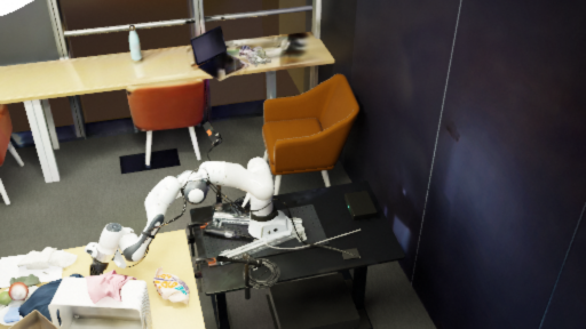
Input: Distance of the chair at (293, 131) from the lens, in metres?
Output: 4.75 m or so.
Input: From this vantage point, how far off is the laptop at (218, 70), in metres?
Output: 4.76 m from the camera.
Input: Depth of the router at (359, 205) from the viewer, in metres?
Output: 3.67 m.
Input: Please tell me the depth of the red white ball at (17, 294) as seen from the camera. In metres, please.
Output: Maybe 3.12 m.
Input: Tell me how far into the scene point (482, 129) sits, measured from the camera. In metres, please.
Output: I'd estimate 3.13 m.
